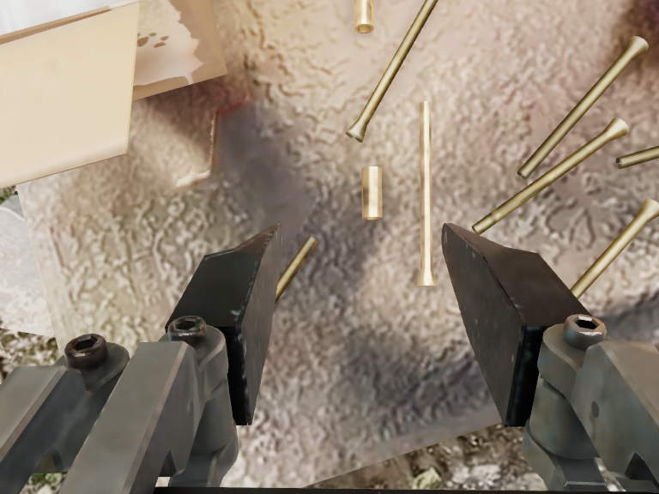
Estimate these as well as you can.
(1) Give me the range from the camera to the short gold collar at (370,180).
Solution: around 0.202 m
(2) How far off is the long gold rod at (425,161) from whoever took this picture?
Solution: around 0.203 m
(3) How far off is the long brass rod at (529,191) from whoever took this picture?
Solution: around 0.198 m
